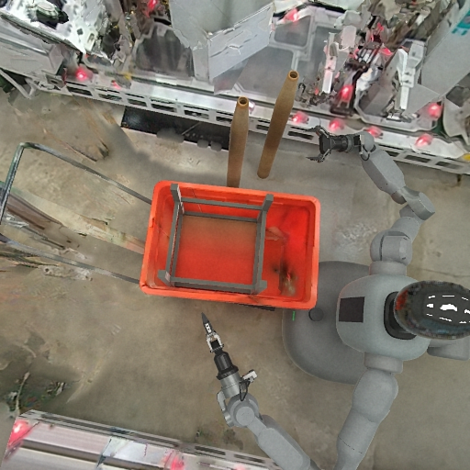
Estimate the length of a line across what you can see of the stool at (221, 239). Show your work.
Actual size ≈ 37.0 cm
Opposite edges: (170, 234), (264, 245)
Size in pixels = √((264 − 170)² + (245 − 234)²) = 95 px
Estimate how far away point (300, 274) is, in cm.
156.7
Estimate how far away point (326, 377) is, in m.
1.612
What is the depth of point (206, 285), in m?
1.587
